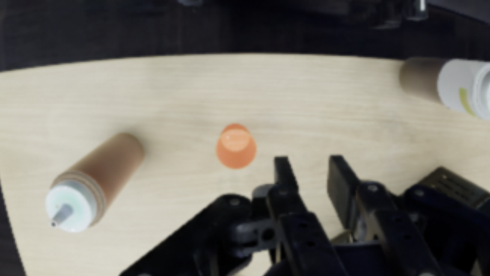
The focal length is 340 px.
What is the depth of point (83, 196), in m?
0.228
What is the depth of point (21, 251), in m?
0.425
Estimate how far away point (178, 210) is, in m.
0.396
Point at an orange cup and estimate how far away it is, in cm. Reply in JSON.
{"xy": [231, 156], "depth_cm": 36.0}
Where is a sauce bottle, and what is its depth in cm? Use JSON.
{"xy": [113, 165], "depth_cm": 28.6}
